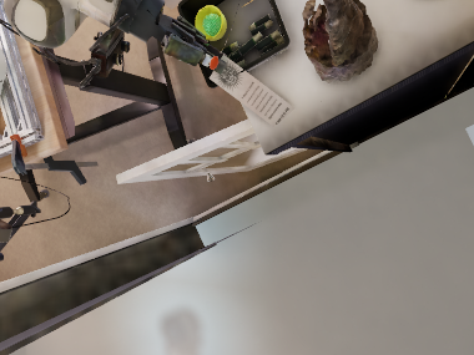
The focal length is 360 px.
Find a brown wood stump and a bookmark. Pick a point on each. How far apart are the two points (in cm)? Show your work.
Brown wood stump: at (349, 50), depth ≈ 55.3 cm
Bookmark: at (263, 106), depth ≈ 67.8 cm
Offset across the image ≈ 14.2 cm
Depth offset = 67.8 − 55.3 = 12.5 cm
Straight-line distance = √(offset across the image² + depth offset²) = √(14.2² + 12.5²) = 18.9 cm
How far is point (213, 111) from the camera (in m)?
1.903
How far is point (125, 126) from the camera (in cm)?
211.6
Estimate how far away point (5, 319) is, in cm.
106.9
